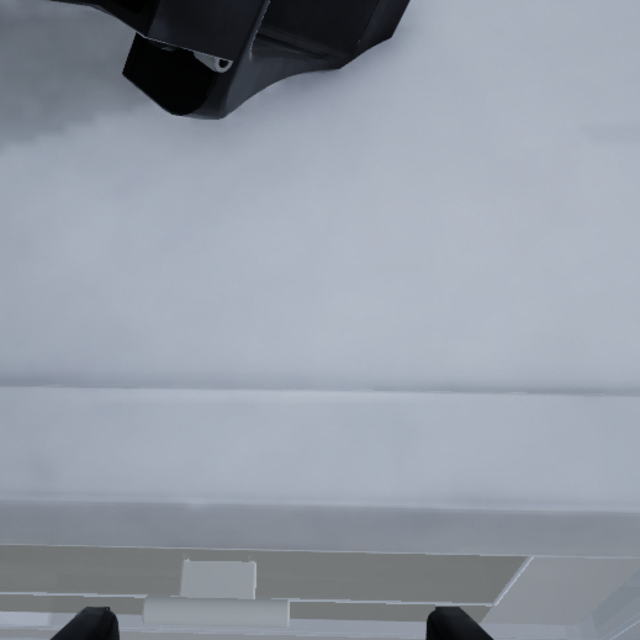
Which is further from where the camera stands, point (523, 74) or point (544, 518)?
point (523, 74)

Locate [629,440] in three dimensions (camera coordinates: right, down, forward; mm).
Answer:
(46, 18, 113)

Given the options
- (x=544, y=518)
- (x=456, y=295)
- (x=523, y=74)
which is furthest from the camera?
(x=523, y=74)

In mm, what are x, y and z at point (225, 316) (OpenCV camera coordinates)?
(-17, -1, 128)

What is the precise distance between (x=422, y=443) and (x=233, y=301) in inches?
1.65

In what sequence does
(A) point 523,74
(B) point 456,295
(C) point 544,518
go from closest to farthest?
(C) point 544,518 < (B) point 456,295 < (A) point 523,74

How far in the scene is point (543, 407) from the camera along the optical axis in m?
0.116

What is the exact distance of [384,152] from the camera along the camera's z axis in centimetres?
15.6

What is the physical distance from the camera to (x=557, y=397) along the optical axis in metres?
0.117

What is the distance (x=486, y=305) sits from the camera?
13.2 centimetres

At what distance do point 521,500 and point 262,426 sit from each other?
3.9cm

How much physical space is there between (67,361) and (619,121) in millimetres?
128

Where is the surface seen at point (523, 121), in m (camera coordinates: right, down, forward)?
(0.045, -0.044, 0.164)

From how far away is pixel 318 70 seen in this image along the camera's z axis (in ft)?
0.548

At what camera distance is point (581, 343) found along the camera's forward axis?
0.419ft

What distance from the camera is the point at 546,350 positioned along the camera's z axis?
0.127 metres

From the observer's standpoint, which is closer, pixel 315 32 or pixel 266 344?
pixel 266 344

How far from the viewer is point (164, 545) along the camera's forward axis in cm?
11.7

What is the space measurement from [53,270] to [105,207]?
1.8 centimetres

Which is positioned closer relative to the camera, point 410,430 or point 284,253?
point 410,430

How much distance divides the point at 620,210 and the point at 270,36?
0.260 ft

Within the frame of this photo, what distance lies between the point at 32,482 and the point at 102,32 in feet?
0.407

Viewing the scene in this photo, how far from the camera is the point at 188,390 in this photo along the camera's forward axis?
115 millimetres
